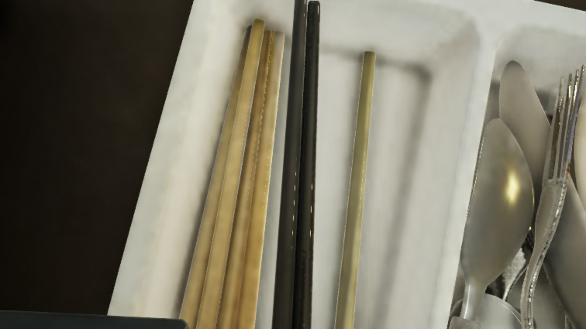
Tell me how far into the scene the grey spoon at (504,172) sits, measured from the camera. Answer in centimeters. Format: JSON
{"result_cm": 20.0}
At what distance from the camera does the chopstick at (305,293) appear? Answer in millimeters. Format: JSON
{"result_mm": 157}
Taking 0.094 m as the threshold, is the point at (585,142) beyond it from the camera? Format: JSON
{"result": true}
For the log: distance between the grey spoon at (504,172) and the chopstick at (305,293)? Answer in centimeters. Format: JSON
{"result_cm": 8.8}
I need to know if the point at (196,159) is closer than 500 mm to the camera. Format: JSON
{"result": true}
